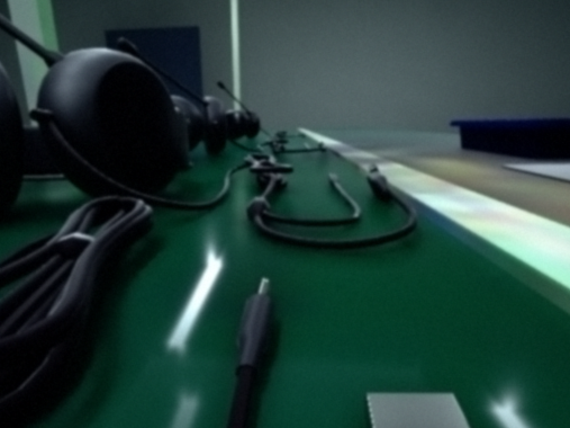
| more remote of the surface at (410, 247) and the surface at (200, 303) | The surface at (410, 247). |
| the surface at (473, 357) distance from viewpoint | 0.080 metres. |
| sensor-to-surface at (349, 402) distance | 0.065 metres. |
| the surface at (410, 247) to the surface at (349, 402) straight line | 0.099 metres. |
